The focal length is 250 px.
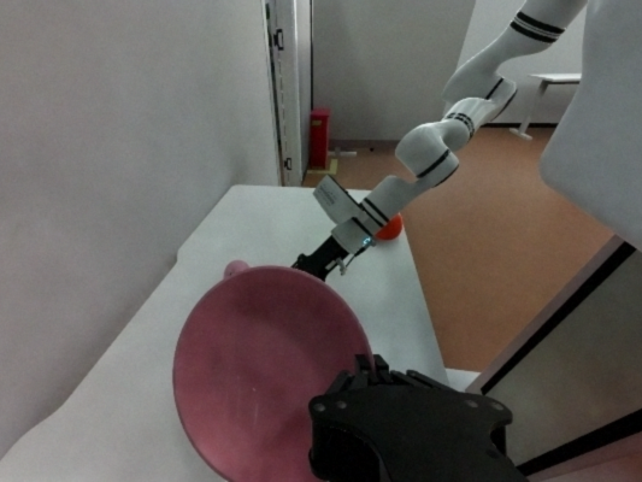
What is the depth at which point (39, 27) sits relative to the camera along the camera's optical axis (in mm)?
295

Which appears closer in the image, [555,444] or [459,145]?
[459,145]

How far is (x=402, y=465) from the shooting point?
0.084 metres

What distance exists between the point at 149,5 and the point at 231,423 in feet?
2.444

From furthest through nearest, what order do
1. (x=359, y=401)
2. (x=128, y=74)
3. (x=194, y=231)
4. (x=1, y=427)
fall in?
1. (x=194, y=231)
2. (x=128, y=74)
3. (x=1, y=427)
4. (x=359, y=401)

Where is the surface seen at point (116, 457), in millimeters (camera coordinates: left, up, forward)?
(267, -281, 295)

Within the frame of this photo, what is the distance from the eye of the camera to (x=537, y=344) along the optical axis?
21.69 inches

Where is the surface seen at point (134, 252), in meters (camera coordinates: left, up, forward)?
(0.389, -0.024, 0.476)

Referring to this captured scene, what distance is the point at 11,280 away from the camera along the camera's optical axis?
0.282 m

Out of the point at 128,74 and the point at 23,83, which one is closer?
the point at 23,83

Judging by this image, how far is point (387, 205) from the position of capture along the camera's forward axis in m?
0.399

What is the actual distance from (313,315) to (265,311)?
4.8cm

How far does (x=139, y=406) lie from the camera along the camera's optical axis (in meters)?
0.341

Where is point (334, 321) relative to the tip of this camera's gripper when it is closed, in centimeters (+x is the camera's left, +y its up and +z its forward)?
(2.1, 1.9, 4.1)

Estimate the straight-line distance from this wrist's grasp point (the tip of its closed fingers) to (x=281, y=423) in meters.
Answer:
0.097

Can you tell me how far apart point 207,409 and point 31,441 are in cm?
34.9

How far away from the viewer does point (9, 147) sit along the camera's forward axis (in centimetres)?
27.2

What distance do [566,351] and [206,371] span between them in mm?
611

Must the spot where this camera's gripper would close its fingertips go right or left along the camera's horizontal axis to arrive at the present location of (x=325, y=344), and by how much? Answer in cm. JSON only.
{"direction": "left", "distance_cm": 2.9}

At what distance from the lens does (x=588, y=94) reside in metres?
0.284

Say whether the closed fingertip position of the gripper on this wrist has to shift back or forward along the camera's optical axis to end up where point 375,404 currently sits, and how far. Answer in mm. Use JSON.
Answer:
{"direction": "back", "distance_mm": 66}

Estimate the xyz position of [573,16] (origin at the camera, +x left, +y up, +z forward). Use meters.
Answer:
(-0.341, 0.307, 0.376)

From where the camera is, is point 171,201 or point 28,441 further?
point 171,201

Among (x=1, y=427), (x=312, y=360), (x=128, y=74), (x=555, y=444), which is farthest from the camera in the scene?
(x=555, y=444)

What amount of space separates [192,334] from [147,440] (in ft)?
0.861

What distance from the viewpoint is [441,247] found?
6.066 feet

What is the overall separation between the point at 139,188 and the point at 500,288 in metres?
1.820
